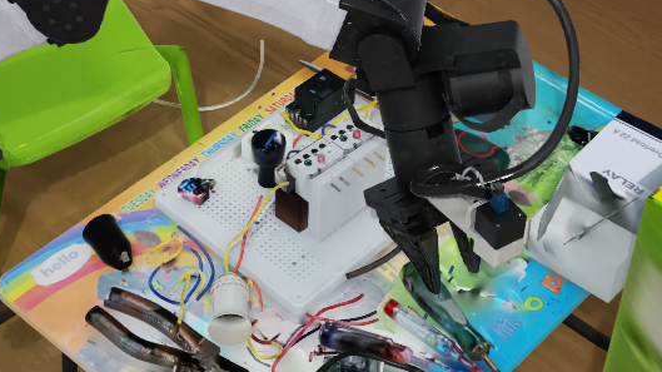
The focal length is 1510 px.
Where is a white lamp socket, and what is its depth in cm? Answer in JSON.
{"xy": [228, 296], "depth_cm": 131.0}
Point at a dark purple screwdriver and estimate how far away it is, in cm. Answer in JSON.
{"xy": [333, 336], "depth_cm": 129.3}
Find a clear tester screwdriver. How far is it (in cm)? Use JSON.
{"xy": [431, 331], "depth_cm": 130.2}
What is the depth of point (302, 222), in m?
1.38
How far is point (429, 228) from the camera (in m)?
1.24
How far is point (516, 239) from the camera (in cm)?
118.9
